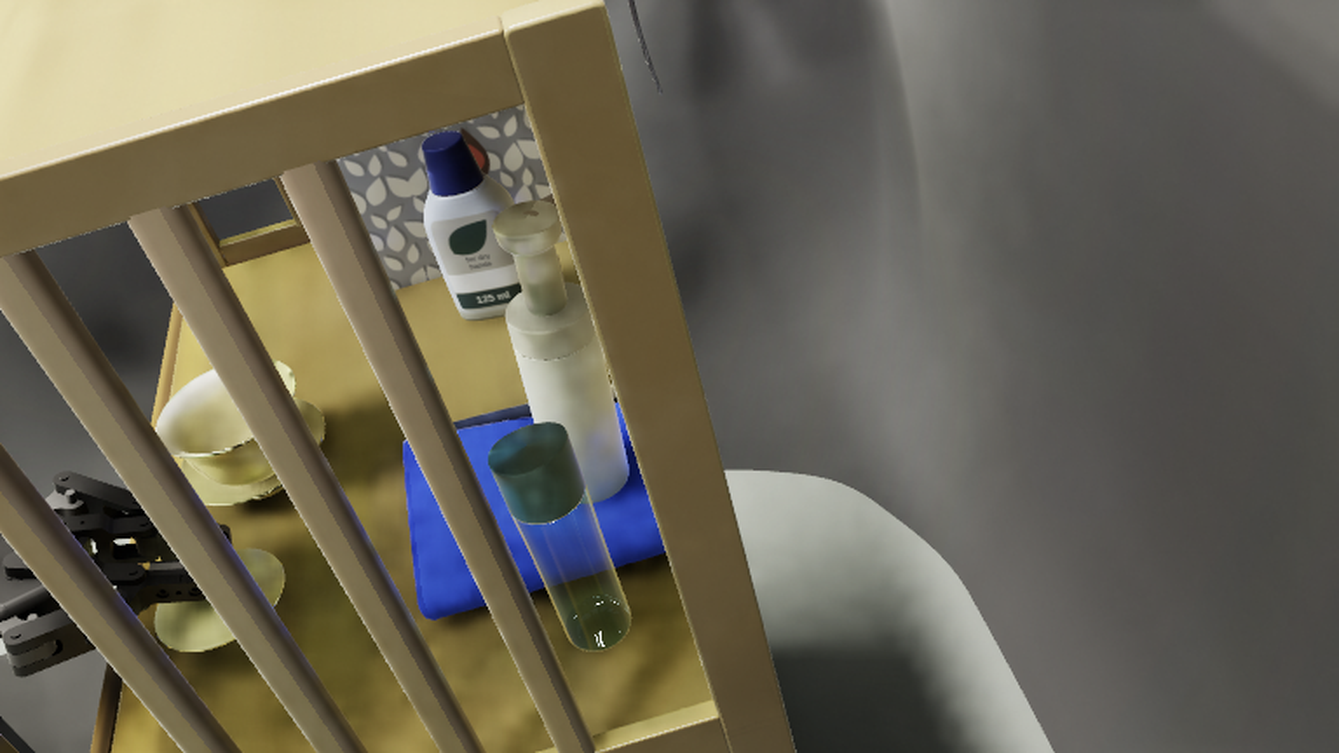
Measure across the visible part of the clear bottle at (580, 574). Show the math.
Actual span ≈ 3.5 cm
Edges: (547, 589), (611, 561)
Span in pixels = sqrt((611 - 547)^2 + (589 - 561)^2) = 70 px
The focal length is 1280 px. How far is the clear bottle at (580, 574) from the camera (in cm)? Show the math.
Distance from the camera = focal length * actual span / span in pixels = 1280 * 3.5 / 70 = 64.0 cm
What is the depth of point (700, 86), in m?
1.601
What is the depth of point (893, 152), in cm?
164.3
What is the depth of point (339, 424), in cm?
85.4
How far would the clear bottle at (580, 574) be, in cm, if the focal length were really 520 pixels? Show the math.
Distance from the camera = focal length * actual span / span in pixels = 520 * 3.5 / 70 = 26.0 cm
